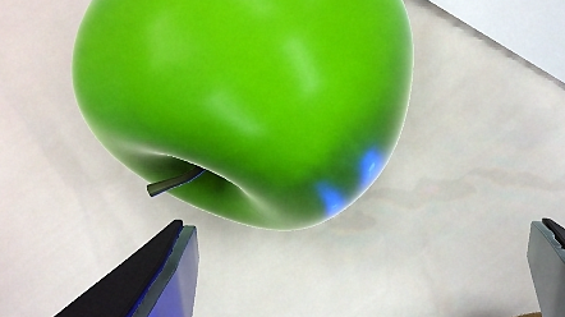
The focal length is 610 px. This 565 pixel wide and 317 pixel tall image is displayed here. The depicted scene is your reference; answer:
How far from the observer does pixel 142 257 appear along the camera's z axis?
93 mm

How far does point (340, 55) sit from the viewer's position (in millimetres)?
119

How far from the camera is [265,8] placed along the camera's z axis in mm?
116

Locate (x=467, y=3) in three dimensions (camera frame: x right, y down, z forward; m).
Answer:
(0.058, -0.049, 0.189)

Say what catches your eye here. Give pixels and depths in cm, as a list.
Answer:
- green apple (206, 95): 11.6 cm

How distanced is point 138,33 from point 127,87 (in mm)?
11

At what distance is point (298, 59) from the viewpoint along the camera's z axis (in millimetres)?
115

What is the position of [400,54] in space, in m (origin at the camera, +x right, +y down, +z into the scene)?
(0.026, -0.023, 0.133)

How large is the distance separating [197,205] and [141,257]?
6.8cm

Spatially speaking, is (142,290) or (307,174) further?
(307,174)

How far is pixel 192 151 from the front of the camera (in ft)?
0.400

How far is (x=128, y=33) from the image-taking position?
121mm

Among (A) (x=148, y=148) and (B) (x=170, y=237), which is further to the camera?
(A) (x=148, y=148)

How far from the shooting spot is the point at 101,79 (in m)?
0.125

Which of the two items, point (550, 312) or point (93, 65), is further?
point (93, 65)

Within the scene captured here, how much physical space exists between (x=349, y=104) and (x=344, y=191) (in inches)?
0.86

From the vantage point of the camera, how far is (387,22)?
0.424ft
